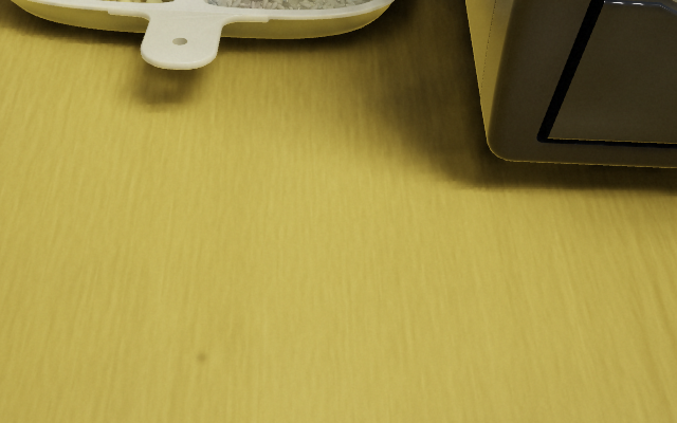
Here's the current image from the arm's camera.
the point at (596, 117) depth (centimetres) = 21.5
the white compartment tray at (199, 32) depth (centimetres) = 25.2
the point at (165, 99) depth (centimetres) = 26.4
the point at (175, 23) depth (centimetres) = 25.5
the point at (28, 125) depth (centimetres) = 25.3
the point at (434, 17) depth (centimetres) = 30.2
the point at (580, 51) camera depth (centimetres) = 19.9
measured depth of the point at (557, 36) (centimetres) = 19.3
